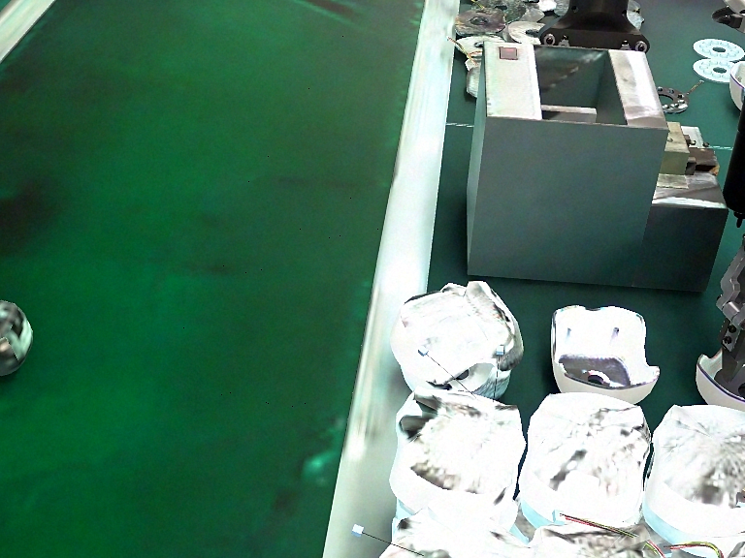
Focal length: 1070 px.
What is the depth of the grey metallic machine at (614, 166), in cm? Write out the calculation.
Physical span: about 19.5 cm
Edges: (470, 156), (716, 174)
Span in the image = sqrt((716 - 470)^2 + (174 - 156)^2) = 247 px
Depth = focal length * physical span / span in the image = 1070 * 19.5 / 247 = 84.5 cm
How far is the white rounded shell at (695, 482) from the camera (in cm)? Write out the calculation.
Physical span: about 7.1 cm
Edges: (695, 406), (695, 534)
Span in the image = 534 - 406 = 128 px
Depth = focal length * physical span / span in the image = 1070 * 7.1 / 128 = 59.4 cm
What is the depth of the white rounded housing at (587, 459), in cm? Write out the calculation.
Physical span: about 6.2 cm
Edges: (527, 451), (644, 467)
Span in the image = sqrt((644 - 527)^2 + (467 - 451)^2) = 118 px
Depth = focal length * physical span / span in the image = 1070 * 6.2 / 118 = 56.2 cm
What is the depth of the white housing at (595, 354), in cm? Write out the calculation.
Physical span: about 6.7 cm
Edges: (551, 353), (644, 356)
Span in the image = sqrt((644 - 551)^2 + (356 - 353)^2) = 93 px
Depth = focal length * physical span / span in the image = 1070 * 6.7 / 93 = 77.1 cm
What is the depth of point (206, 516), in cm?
65.4
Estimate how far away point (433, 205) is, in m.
0.94
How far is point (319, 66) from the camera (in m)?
1.15
